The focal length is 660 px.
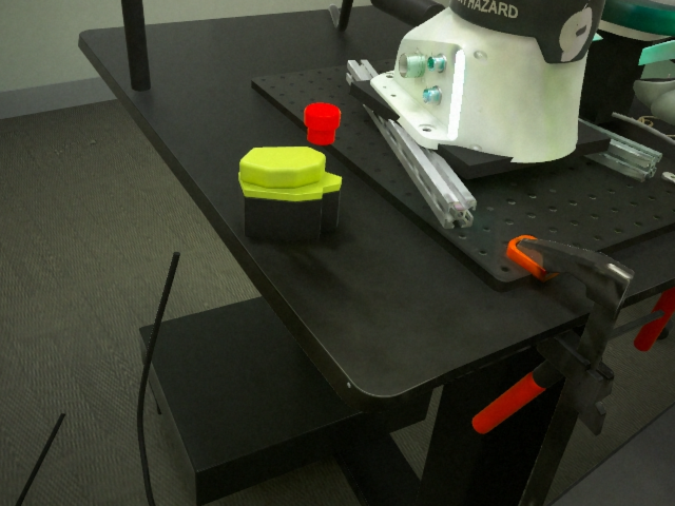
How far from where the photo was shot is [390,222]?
55.3cm

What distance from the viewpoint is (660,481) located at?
1.240 feet

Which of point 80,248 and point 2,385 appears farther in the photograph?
point 80,248

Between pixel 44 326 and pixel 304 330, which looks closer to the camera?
pixel 304 330

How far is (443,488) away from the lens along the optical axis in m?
0.826

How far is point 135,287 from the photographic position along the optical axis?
164.7 cm

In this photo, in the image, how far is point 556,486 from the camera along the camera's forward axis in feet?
4.094

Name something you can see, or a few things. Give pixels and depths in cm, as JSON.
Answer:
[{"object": "green black block", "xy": [268, 177], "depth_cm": 49.0}]

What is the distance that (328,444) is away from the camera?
1101 millimetres

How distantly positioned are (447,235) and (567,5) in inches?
7.89

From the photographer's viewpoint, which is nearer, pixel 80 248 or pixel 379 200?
pixel 379 200

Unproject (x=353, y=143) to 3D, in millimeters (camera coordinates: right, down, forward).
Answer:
(16, -108, 650)

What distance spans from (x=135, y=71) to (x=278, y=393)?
1.972 feet

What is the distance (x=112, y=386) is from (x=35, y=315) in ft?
1.031

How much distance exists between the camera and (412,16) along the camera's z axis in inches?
27.42

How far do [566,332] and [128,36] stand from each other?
539 mm

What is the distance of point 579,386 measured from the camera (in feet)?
1.605

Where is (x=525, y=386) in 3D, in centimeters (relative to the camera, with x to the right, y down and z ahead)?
(15.4, 10.9, 53.6)
